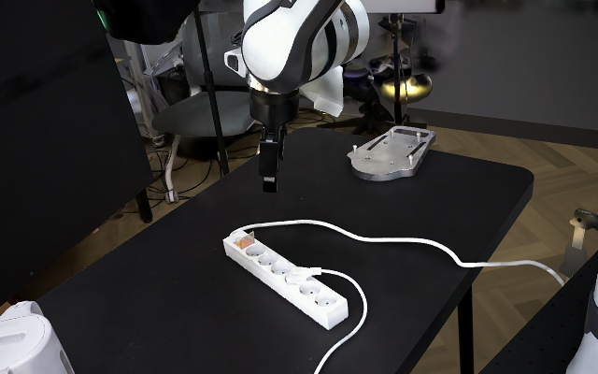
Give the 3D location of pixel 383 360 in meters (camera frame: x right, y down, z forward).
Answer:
(0.133, 0.273, 0.910)

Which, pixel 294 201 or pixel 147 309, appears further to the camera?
pixel 294 201

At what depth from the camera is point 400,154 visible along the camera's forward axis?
4.785ft

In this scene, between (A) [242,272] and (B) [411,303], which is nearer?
(B) [411,303]

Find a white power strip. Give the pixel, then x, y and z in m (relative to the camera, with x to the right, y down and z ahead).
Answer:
(310, 299), at (0.020, 0.194, 0.994)

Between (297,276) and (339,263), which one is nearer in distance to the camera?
(297,276)

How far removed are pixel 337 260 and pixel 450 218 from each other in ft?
0.89

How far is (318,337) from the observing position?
971 mm

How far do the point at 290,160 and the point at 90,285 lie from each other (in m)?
0.61

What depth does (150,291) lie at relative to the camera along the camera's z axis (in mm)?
1131

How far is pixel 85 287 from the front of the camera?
1.17 meters

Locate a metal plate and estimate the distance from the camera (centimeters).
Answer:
(397,152), 146.9 centimeters

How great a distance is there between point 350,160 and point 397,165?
5.00 inches

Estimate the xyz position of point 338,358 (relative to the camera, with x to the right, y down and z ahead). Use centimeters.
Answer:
(6.4, 27.4, 92.4)

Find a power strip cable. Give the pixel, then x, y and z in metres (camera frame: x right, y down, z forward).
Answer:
(492,263), at (0.361, 0.142, 1.076)

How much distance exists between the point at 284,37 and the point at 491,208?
76.9 centimetres

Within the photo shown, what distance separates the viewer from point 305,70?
0.66 m

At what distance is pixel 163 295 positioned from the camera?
1.11 meters

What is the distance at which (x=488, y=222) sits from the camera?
119.9 centimetres

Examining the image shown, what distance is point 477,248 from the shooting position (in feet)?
3.70
